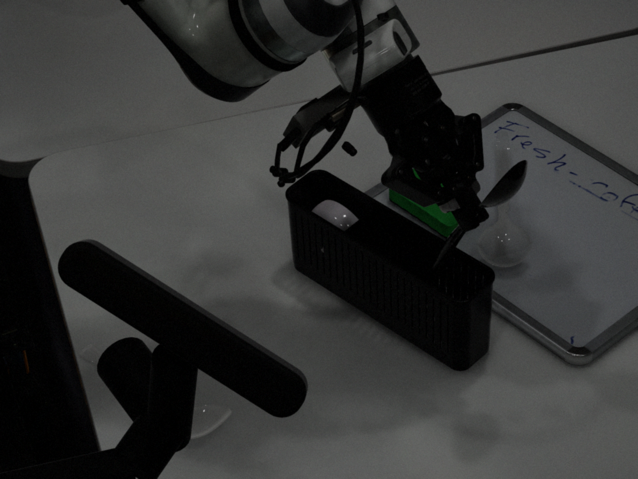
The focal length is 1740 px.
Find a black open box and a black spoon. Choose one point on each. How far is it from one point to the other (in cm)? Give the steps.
Black open box: pixel (434, 325), depth ~ 185.5 cm
Black spoon: pixel (516, 180), depth ~ 166.1 cm
Difference across the image ~ 16.1 cm
Depth difference = 185.5 - 166.1 = 19.4 cm
Distance = sqrt(difference across the image**2 + depth difference**2) = sqrt(16.1**2 + 19.4**2) = 25.2 cm
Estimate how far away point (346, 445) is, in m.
1.804
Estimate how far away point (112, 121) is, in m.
2.213
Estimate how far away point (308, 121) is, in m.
1.735
